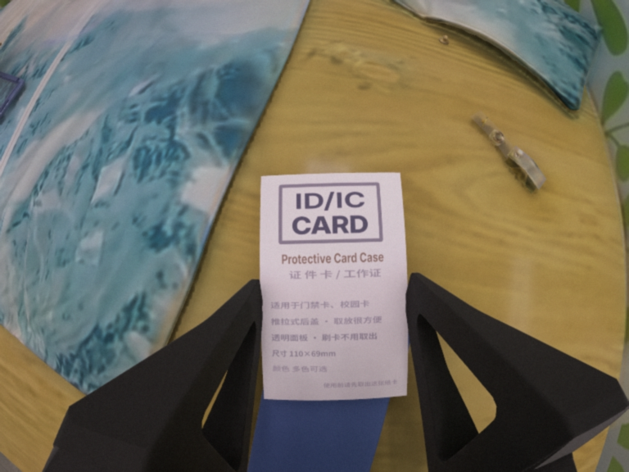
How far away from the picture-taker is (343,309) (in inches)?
4.16

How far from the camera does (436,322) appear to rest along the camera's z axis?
0.251 feet

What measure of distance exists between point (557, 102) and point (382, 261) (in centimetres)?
21.4

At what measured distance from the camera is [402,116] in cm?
16.3

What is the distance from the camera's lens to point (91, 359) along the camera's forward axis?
0.398 feet

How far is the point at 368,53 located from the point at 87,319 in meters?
0.235

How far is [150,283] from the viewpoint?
132 mm

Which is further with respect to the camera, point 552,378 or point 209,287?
point 209,287

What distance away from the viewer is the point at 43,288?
0.419 feet

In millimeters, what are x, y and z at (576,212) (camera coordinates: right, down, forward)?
(175, -16, 148)

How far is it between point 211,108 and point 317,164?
70mm

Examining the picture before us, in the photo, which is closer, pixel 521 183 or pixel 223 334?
pixel 223 334

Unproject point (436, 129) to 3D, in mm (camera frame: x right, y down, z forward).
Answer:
(72, -62, 161)

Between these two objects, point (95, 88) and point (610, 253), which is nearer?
point (610, 253)

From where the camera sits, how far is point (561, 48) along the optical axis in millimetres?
157

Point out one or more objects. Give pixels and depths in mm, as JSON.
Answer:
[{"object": "white card", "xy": [339, 351], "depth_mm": 103}]

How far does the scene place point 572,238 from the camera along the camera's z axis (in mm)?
144

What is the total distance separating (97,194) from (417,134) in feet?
0.619
